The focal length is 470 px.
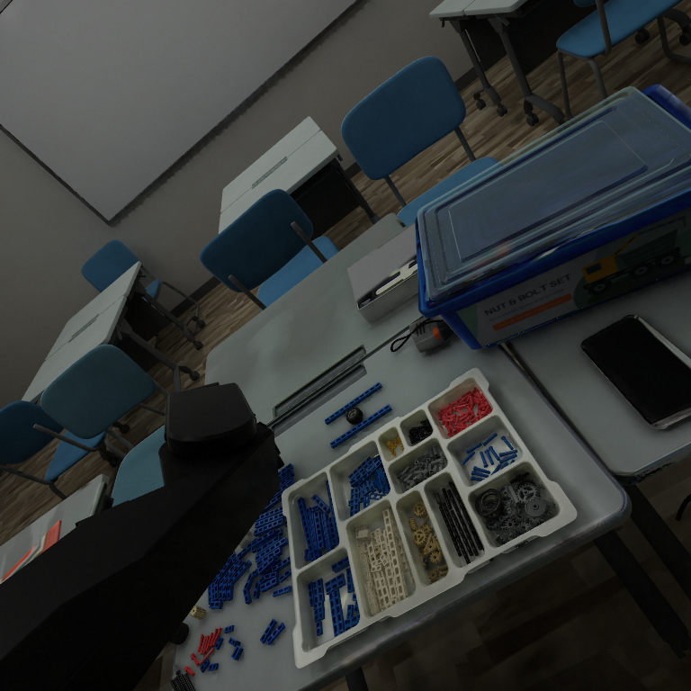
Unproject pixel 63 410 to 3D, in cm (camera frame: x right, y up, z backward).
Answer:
(-104.5, -24.2, -173.4)

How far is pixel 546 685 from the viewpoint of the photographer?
95.3 centimetres

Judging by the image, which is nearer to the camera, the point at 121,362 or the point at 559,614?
the point at 559,614

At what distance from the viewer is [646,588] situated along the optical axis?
0.841m

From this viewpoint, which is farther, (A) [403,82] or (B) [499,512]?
(A) [403,82]

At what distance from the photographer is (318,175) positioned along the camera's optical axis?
222.5 centimetres

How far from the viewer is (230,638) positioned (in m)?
0.686

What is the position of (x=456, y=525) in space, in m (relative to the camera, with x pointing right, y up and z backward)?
(0.142, -0.231, -0.598)

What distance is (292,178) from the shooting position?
2.135 metres

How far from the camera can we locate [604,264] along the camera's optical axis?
625 mm

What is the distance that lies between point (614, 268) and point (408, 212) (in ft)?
4.023

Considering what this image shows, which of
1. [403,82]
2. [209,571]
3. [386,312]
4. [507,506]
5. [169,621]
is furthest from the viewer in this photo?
[403,82]

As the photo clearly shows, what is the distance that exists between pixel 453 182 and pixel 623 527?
123.3 centimetres

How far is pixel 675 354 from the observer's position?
1.845 ft

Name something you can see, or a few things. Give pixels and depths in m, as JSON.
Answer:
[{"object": "smartphone", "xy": [664, 371], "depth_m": 0.557}, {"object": "chair", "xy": [380, 116], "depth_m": 1.655}, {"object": "white sorting tray", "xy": [376, 441], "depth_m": 0.740}]

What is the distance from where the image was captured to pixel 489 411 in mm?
671

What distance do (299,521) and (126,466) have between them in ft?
4.307

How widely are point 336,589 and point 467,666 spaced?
643 millimetres
